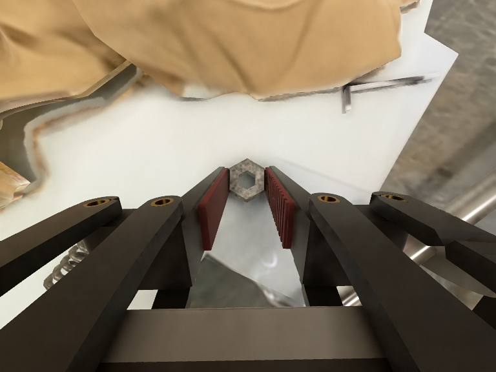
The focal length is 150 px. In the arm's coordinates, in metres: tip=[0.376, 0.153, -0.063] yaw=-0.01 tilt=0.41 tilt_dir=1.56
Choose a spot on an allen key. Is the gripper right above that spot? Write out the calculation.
Allen key: at (351, 88)
Where the gripper would land: (247, 181)
Error right in the picture ≈ 0.092 m
Error up in the picture ≈ 0.081 m
Picture right, in the arm's axes = (cos(yaw), sin(yaw)) = (cos(-0.01), sin(-0.01)) = (1.000, -0.010)
Picture up, in the arm's axes = (-sin(yaw), cos(yaw)) = (0.010, 1.000)
Move = error right · picture right + error up · picture up = 0.092 · (1.000, -0.010) + 0.081 · (0.010, 1.000) = (0.093, 0.080) m
New position = tip + move = (0.376, 0.153) + (0.093, 0.080) = (0.469, 0.233) m
Distance to move = √(0.093² + 0.080²) = 0.123 m
Lined up (within 0.02 m)? 0.123 ≥ 0.02, so no
